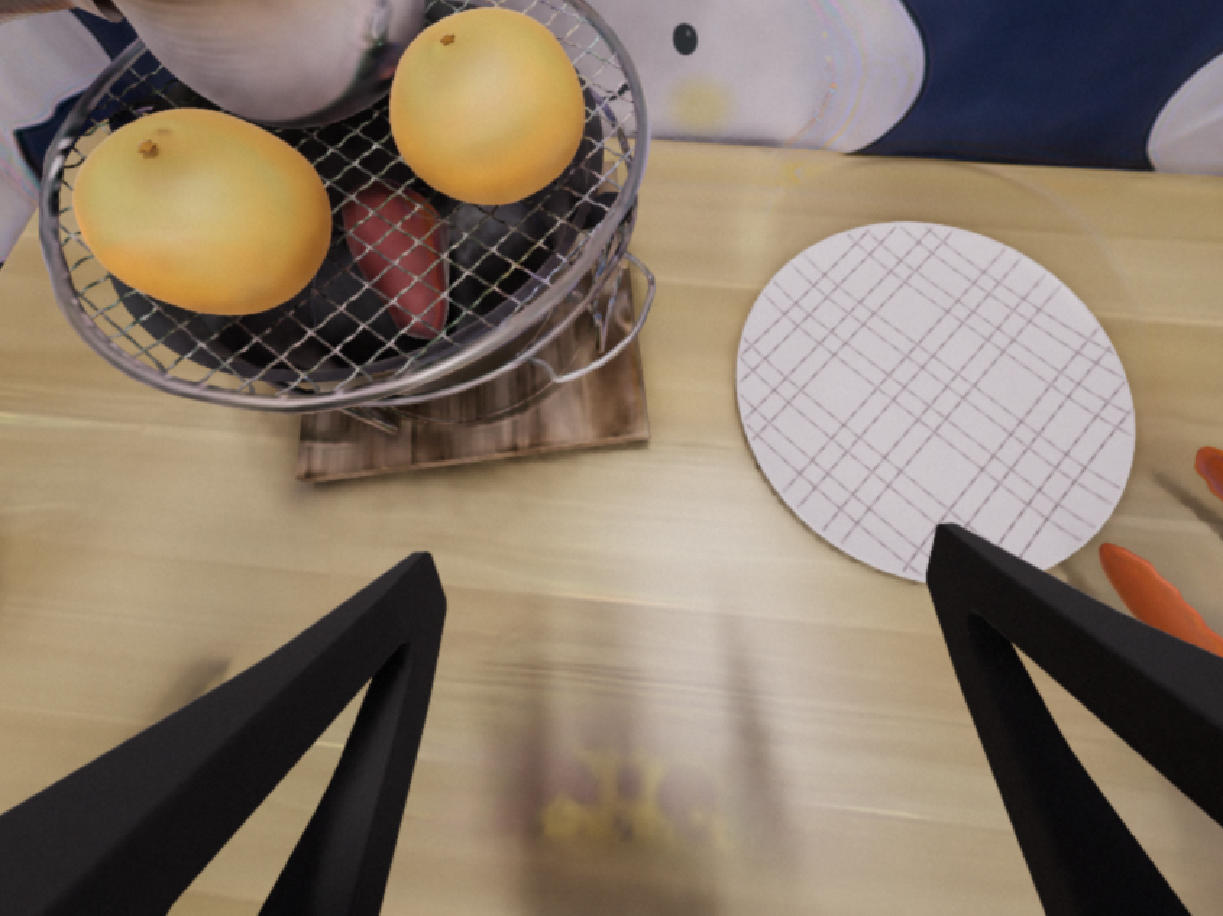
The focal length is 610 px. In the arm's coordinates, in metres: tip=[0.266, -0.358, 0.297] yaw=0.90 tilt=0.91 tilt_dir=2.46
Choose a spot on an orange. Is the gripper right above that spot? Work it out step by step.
Orange: at (183, 181)
Spot straight below the gripper: (678, 617)
Error right in the image ≈ -0.148 m
Error up in the image ≈ 0.127 m
Image right, in the arm's axes = (cos(yaw), sin(yaw)) = (cos(0.90), sin(0.90)) = (0.622, 0.783)
Image up, in the arm's axes = (-sin(yaw), cos(yaw)) = (-0.783, 0.622)
Move = error right × image right + error up × image up = -0.148 × (0.622, 0.783) + 0.127 × (-0.783, 0.622) = (-0.191, -0.037) m
New position = tip + move = (0.266, -0.358) + (-0.191, -0.037) = (0.075, -0.395) m
Length of the move = √((-0.191)² + (-0.037)²) = 0.195 m
Lined up (within 0.02 m)? 0.195 ≥ 0.02, so no
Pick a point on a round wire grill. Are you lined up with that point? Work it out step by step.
Round wire grill: at (417, 374)
Spot straight below the gripper: (678, 617)
Error right in the image ≈ -0.088 m
Error up in the image ≈ 0.079 m
Image right, in the arm's axes = (cos(yaw), sin(yaw)) = (cos(0.90), sin(0.90)) = (0.622, 0.783)
Image up, in the arm's axes = (-sin(yaw), cos(yaw)) = (-0.783, 0.622)
Move = error right × image right + error up × image up = -0.088 × (0.622, 0.783) + 0.079 × (-0.783, 0.622) = (-0.117, -0.020) m
New position = tip + move = (0.266, -0.358) + (-0.117, -0.020) = (0.149, -0.378) m
Length of the move = √((-0.117)² + (-0.020)²) = 0.119 m
Lined up (within 0.02 m)? 0.119 ≥ 0.02, so no
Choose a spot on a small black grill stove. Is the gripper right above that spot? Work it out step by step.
Small black grill stove: at (507, 355)
Spot straight below the gripper: (678, 617)
Error right in the image ≈ -0.088 m
Error up in the image ≈ 0.140 m
Image right, in the arm's axes = (cos(yaw), sin(yaw)) = (cos(0.90), sin(0.90)) = (0.622, 0.783)
Image up, in the arm's axes = (-sin(yaw), cos(yaw)) = (-0.783, 0.622)
Move = error right × image right + error up × image up = -0.088 × (0.622, 0.783) + 0.140 × (-0.783, 0.622) = (-0.164, 0.018) m
New position = tip + move = (0.266, -0.358) + (-0.164, 0.018) = (0.102, -0.340) m
Length of the move = √((-0.164)² + 0.018²) = 0.165 m
Lined up (within 0.02 m)? 0.165 ≥ 0.02, so no
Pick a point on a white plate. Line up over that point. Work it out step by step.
White plate: at (863, 346)
Spot straight below the gripper: (678, 617)
Error right in the image ≈ 0.137 m
Error up in the image ≈ 0.167 m
Image right, in the arm's axes = (cos(yaw), sin(yaw)) = (cos(0.90), sin(0.90)) = (0.622, 0.783)
Image up, in the arm's axes = (-sin(yaw), cos(yaw)) = (-0.783, 0.622)
Move = error right × image right + error up × image up = 0.137 × (0.622, 0.783) + 0.167 × (-0.783, 0.622) = (-0.046, 0.211) m
New position = tip + move = (0.266, -0.358) + (-0.046, 0.211) = (0.220, -0.147) m
Length of the move = √((-0.046)² + 0.211²) = 0.216 m
Lined up to begin with (within 0.02 m)? 0.216 ≥ 0.02, so no
